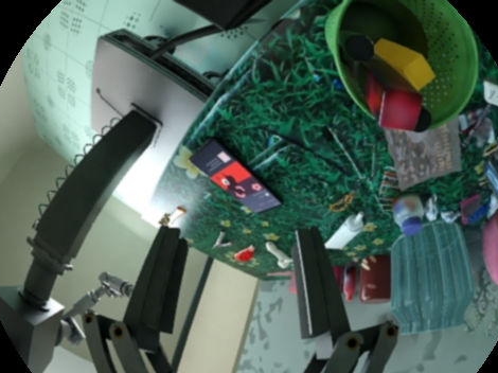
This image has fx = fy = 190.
Left/right offset of the smartphone at pixel (225, 170) with respect to the end effector? I need it in mm. Reply in plain English. Close to 35 mm left.
Which would be closer to the fingertips, the spot at pixel (195, 171) or the spot at pixel (294, 221)? Reply in plain English. The spot at pixel (195, 171) is nearer.
Is the robot's tool lined up with the spot at pixel (317, 103), allowing 50 mm of error? Yes or no? no
In the direction the gripper is pointing, how far off is the smartphone at pixel (225, 170)? I need it in mm. Reply in plain English. The smartphone at pixel (225, 170): 174 mm.
